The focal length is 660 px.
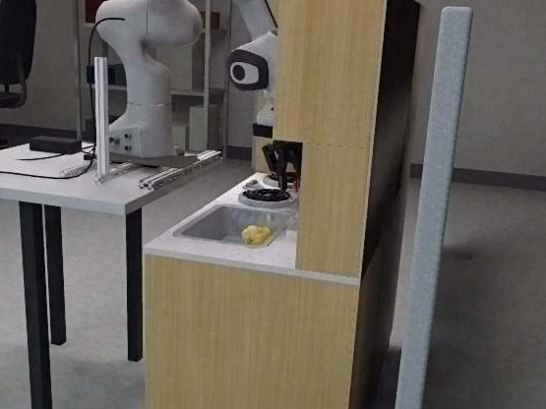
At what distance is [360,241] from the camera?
105.8cm

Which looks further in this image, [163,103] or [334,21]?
[163,103]

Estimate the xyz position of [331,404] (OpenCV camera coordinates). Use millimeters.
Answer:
(101, 347, 1142)

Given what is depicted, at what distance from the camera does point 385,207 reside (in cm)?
134.5

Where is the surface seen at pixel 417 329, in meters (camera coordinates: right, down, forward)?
(0.214, 0.186, 0.984)

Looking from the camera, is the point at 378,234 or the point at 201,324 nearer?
the point at 201,324

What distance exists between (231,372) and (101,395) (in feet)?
2.487

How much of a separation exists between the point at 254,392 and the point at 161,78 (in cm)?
82.0

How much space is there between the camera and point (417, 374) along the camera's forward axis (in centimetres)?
100.0

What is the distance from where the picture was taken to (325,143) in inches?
40.78

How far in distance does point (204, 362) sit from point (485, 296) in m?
1.738

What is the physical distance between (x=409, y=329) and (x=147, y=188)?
0.677 m

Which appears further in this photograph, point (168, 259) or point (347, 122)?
point (168, 259)

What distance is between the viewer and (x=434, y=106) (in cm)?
90.3

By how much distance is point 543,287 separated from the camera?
9.066 ft

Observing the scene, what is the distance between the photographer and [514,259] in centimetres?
310.0

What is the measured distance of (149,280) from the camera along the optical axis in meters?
1.183

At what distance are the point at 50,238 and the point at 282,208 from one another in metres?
0.853

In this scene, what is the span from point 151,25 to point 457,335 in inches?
57.16

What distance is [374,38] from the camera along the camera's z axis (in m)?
0.979

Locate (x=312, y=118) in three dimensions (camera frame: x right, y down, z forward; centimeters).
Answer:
(6.1, -13.3, 103.2)

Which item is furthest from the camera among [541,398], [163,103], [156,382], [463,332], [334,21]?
[463,332]

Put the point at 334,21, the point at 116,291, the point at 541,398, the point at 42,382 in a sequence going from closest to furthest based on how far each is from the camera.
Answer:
the point at 334,21
the point at 42,382
the point at 541,398
the point at 116,291
